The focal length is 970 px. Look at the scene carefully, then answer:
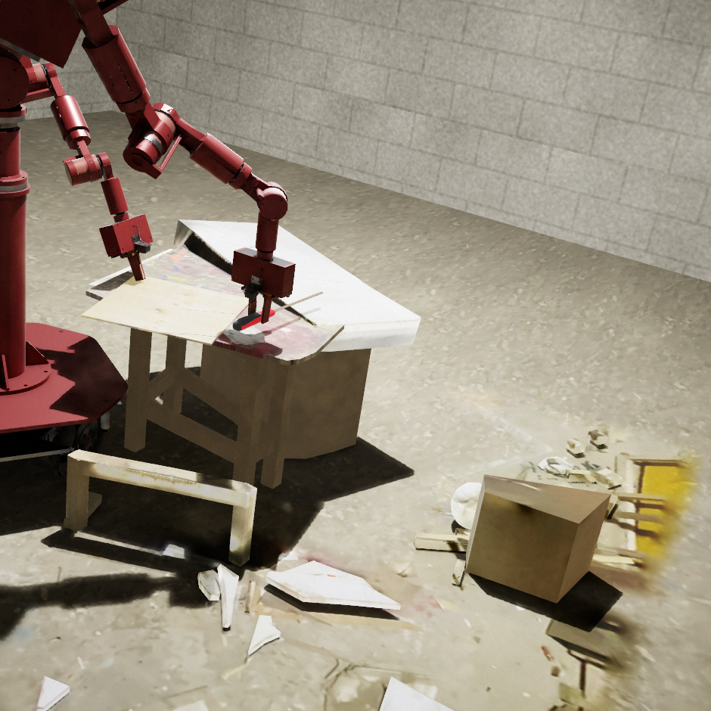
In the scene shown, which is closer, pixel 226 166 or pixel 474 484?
pixel 226 166

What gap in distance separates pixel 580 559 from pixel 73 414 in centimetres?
121.8

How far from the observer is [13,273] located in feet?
7.235

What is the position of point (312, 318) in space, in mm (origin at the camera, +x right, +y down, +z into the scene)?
(-107, -90, 2384)

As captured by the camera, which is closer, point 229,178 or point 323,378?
point 229,178

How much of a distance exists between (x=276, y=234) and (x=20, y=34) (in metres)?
0.653

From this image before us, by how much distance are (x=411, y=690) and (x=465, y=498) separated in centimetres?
62.2

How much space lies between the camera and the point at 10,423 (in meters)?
2.139

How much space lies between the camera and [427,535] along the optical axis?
2373mm

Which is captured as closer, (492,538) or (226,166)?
(226,166)

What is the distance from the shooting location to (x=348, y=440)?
2.753 metres

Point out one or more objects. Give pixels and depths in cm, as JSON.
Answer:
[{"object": "brown carton", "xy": [560, 526], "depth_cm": 216.8}, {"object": "pale offcut", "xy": [265, 625], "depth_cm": 200.6}, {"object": "small white triangular offcut", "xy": [59, 689], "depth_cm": 176.8}, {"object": "light wooden plywood sheet", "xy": [163, 313], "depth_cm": 228.2}]

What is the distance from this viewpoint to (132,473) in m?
2.142

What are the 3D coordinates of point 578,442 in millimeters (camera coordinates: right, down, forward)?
(667, 261, 2915)

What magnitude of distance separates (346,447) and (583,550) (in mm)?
768

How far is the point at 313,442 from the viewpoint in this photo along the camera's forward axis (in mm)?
2660

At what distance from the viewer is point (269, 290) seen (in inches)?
85.57

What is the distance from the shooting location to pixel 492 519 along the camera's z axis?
2229mm
